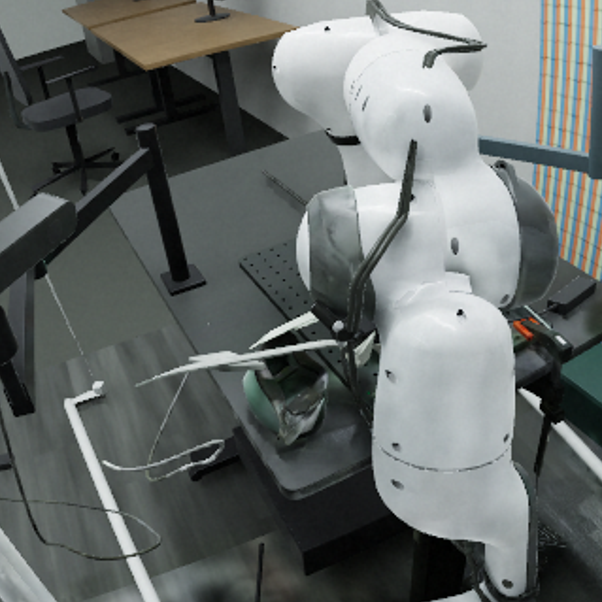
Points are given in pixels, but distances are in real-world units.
Distance (the spot at pixel (x=233, y=580), the spot at pixel (x=436, y=385)) - 1.23 m
measured depth of the spot at pixel (x=482, y=450) - 0.46 m
more distant: the spot at pixel (x=317, y=159) or the spot at pixel (x=436, y=82) - The spot at pixel (x=317, y=159)
lens-to-spot at pixel (x=70, y=512) distance - 1.70 m
less depth (the spot at pixel (x=246, y=574) vs the spot at pixel (x=436, y=385)) - The spot at pixel (x=436, y=385)
